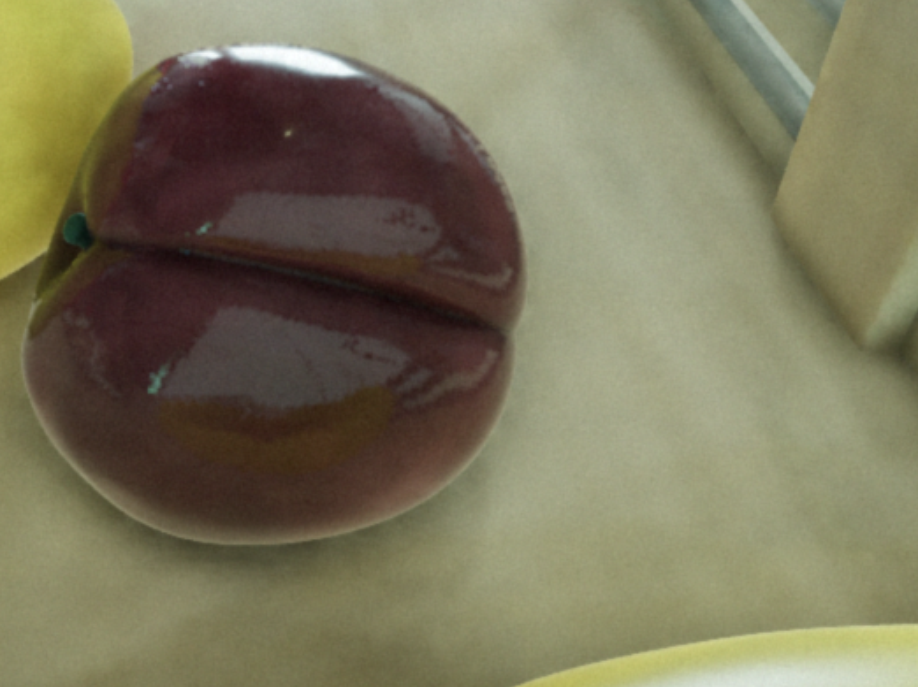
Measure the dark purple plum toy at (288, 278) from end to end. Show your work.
True size ~ 5.0 cm
Edge pixels: (220, 544), (346, 55)
Size in pixels = sqrt((346 - 220)**2 + (544 - 55)**2) = 505 px
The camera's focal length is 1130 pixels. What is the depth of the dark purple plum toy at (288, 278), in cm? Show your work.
Depth = focal length * true size / size in pixels = 1130 * 5.0 / 505 = 11.2 cm
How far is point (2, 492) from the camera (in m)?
0.130
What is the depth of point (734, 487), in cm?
13.8
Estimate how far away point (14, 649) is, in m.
0.116
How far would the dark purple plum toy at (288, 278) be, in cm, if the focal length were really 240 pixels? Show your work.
Depth = focal length * true size / size in pixels = 240 * 5.0 / 505 = 2.4 cm
